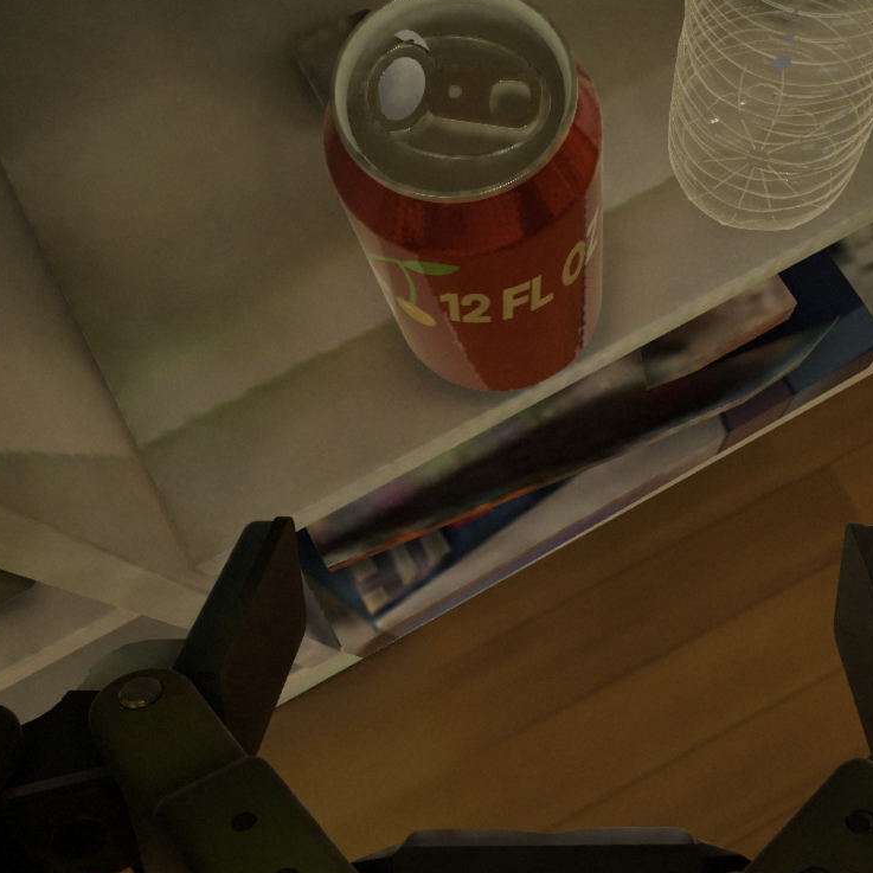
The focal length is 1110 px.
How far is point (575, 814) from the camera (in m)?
0.658
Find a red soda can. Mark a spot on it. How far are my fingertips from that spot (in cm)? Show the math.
Where the fingertips would meet: at (569, 527), depth ≈ 18.8 cm
Red soda can: at (517, 296), depth ≈ 27.5 cm
Forward = object depth - fingertip depth = 27.5 - 18.8 = 8.7 cm
Right of the fingertips ≈ -1.5 cm
Down from the fingertips ≈ -4.9 cm
Distance = sqrt(forward^2 + right^2 + down^2) = sqrt(8.7^2 + (-1.5)^2 + (-4.9)^2) = 10.1 cm
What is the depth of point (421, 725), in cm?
67.3
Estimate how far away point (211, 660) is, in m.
0.140
